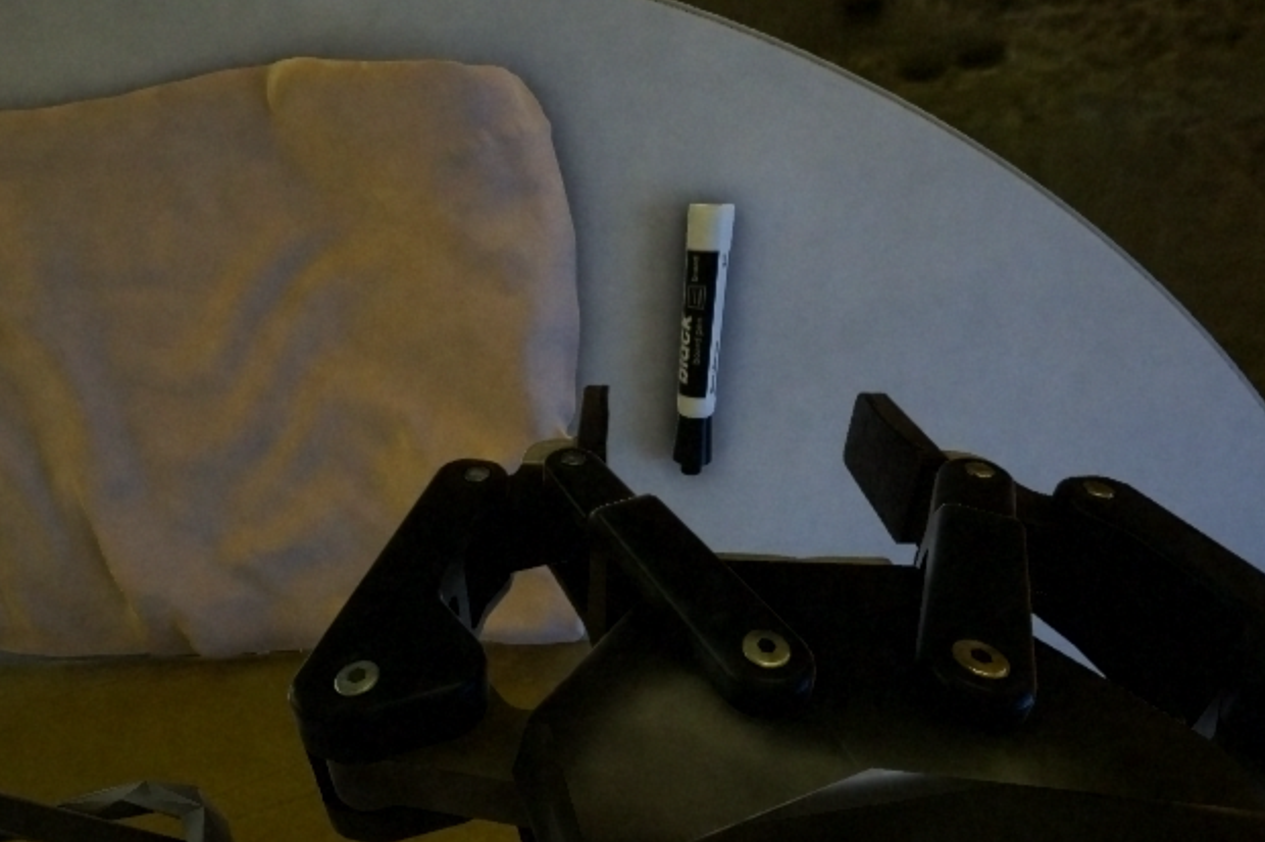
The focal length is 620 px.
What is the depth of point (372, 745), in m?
0.073
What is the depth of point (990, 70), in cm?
85.5
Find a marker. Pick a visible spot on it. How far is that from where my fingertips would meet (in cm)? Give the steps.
Where the fingertips would meet: at (726, 410), depth: about 17.0 cm
Marker: at (715, 274), depth: about 25.5 cm
Ahead = object depth - fingertip depth = 25.5 - 17.0 = 8.5 cm
Right of the fingertips: about 1.5 cm
Down from the fingertips: about -5.9 cm
Straight-line distance = sqrt(ahead^2 + right^2 + down^2) = sqrt(8.5^2 + 1.5^2 + (-5.9)^2) = 10.5 cm
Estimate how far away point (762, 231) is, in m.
0.265
